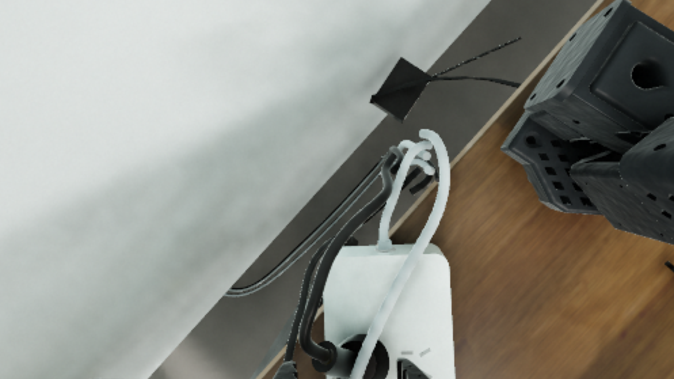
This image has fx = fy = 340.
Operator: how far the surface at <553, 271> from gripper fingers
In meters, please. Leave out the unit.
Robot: 0.133
